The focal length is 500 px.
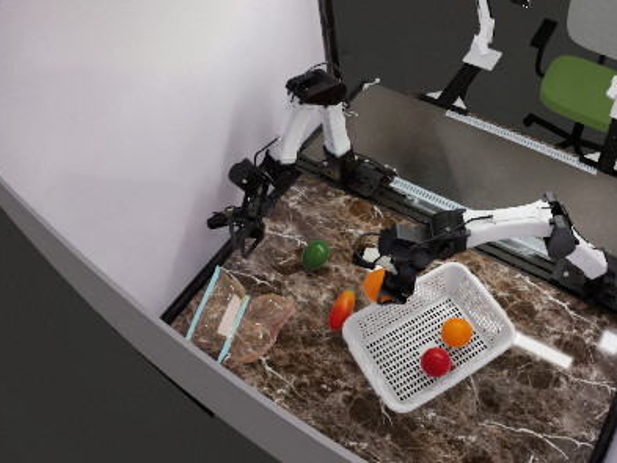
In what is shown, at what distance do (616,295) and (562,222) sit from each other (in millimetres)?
457

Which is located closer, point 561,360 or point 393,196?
point 561,360

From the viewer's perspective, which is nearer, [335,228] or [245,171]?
[245,171]

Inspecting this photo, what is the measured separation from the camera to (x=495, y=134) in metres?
1.573

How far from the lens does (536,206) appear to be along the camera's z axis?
91.2 centimetres

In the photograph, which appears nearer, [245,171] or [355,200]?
[245,171]

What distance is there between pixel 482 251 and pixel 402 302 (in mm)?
409

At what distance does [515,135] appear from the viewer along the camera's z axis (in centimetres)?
155.7

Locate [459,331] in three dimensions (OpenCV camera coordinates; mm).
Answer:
(352, 240, 1122)

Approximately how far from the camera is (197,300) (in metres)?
1.363

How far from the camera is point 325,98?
3.858ft

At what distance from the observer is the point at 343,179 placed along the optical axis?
149.3 centimetres

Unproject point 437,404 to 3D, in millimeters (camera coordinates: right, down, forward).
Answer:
(300, 412, 1107)

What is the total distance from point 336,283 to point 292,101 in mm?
495

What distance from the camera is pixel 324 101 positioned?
118.0cm

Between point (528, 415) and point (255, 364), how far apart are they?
2.239ft

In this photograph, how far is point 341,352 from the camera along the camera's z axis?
122.1cm
